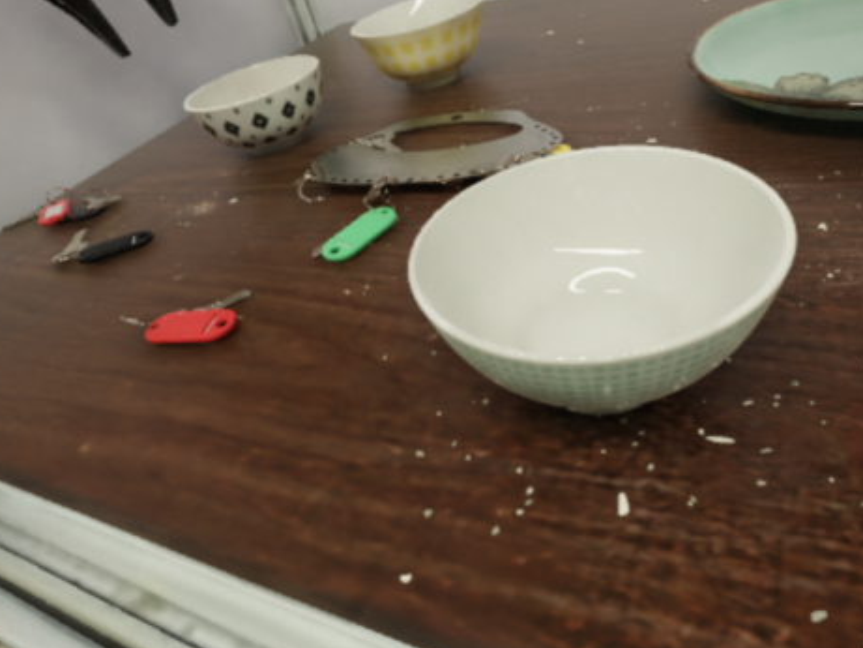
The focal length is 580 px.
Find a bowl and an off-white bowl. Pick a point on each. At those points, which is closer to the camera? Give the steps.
Bowl: pixel (424, 51), depth ≈ 45.4 cm
Off-white bowl: pixel (575, 248), depth ≈ 22.3 cm
Depths: 22.3 < 45.4
Closer to the camera: off-white bowl
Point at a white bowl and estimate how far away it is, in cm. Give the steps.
Position in the image: (236, 115)
Opposite edges: (202, 129), (321, 89)
Span in pixels = √((321 - 202)² + (129 - 89)²) = 126 px
Actual span ≈ 9.5 cm
Distance = focal length · actual span / span in pixels = 580 · 9.5 / 126 = 43.7 cm
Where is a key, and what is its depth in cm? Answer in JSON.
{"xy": [186, 326], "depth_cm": 28.1}
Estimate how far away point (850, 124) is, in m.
0.30
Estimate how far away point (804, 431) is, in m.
0.17
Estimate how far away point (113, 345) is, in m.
0.29
